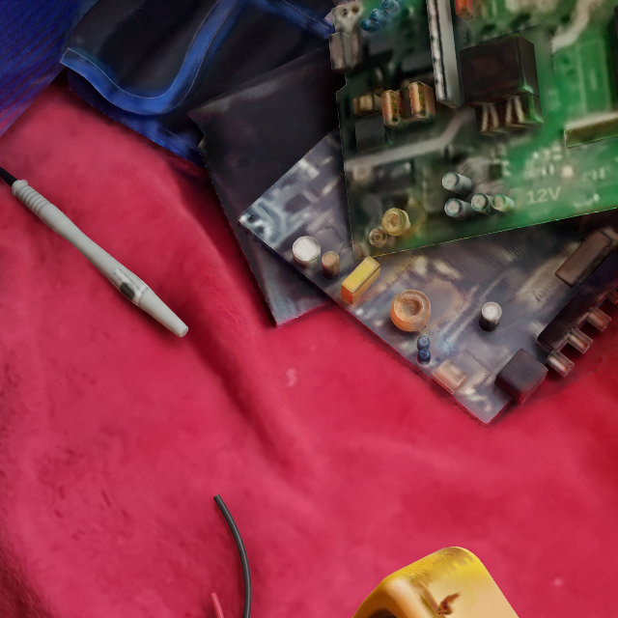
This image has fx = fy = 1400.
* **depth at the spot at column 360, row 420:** 61.5 cm
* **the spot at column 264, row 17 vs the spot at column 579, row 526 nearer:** the spot at column 579, row 526
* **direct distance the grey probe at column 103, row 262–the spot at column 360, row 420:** 14.0 cm
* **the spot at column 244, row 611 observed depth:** 58.2 cm
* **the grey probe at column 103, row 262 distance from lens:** 64.4 cm
